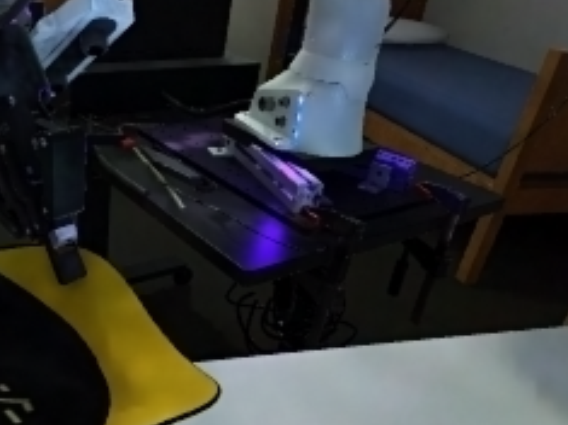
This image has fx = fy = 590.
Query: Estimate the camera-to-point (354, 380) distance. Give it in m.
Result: 0.523 m
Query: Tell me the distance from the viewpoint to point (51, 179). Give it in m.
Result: 0.353 m
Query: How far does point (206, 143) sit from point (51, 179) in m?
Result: 0.754 m
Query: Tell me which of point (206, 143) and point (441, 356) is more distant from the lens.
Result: Point (206, 143)
